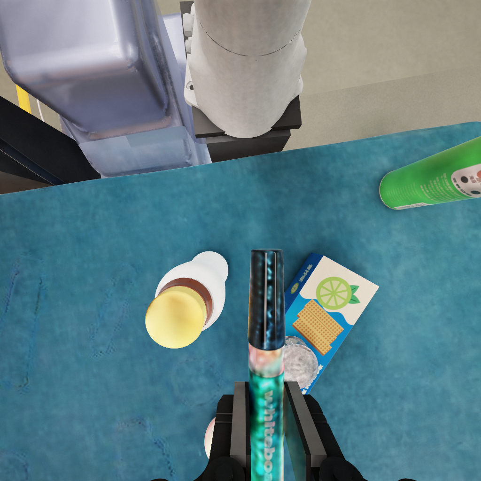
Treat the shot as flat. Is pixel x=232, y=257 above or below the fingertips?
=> above
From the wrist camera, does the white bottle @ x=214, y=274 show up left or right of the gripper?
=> left
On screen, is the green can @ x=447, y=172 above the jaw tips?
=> yes
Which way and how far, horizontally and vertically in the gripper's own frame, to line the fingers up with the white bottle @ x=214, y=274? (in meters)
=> left: 0.036; up: 0.043
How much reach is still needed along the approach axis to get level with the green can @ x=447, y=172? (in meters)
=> 0.154
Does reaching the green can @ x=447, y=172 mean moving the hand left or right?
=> right
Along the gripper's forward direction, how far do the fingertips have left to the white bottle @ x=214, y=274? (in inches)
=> 4.1
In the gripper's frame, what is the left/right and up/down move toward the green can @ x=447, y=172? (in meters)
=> right: 0.223; up: 0.150
